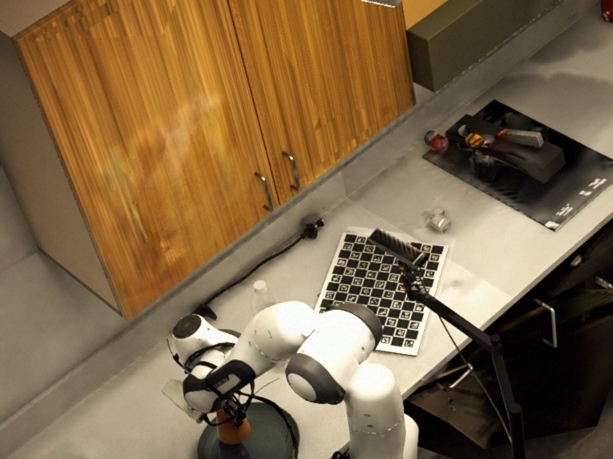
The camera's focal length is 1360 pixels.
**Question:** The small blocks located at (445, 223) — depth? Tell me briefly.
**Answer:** Estimated at 3.67 metres.

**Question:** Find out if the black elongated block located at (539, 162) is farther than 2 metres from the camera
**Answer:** yes

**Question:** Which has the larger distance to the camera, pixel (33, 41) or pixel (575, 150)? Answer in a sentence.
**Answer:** Pixel (575, 150) is the more distant one.

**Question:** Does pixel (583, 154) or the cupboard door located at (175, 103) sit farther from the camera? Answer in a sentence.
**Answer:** Pixel (583, 154) is farther.

